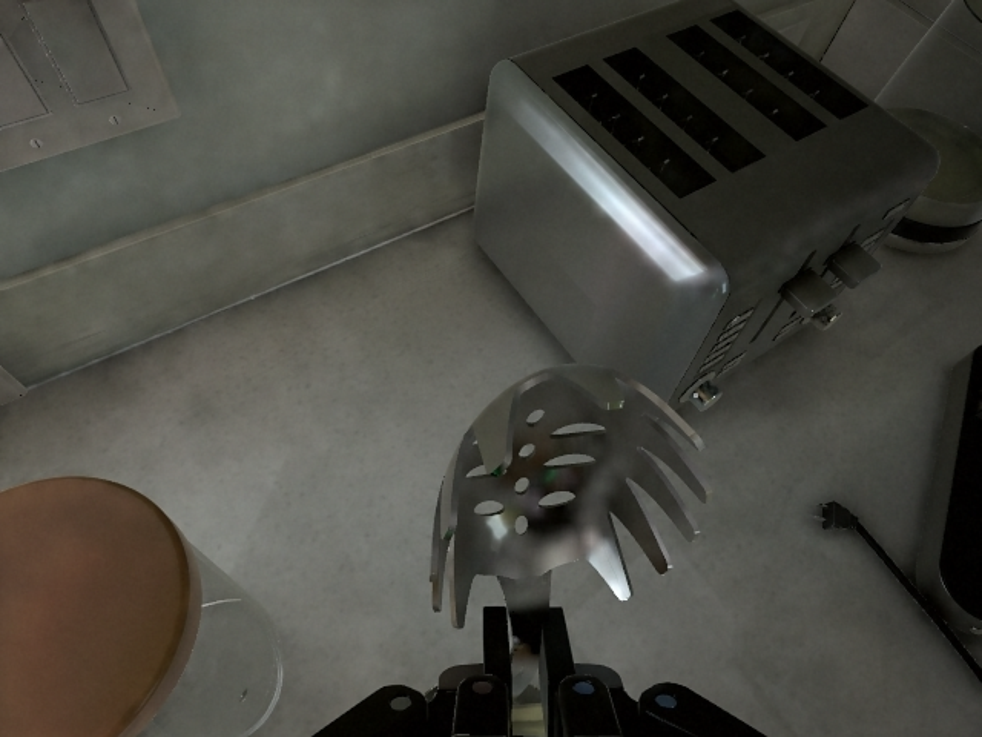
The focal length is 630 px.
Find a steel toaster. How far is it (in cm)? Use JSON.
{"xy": [724, 200], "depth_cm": 40.6}
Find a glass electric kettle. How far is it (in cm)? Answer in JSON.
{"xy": [933, 247], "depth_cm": 66.3}
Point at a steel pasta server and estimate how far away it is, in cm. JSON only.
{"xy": [574, 541], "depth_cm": 18.0}
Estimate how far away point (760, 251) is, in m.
0.388
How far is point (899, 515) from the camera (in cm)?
51.9
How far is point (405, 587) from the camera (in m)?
0.459
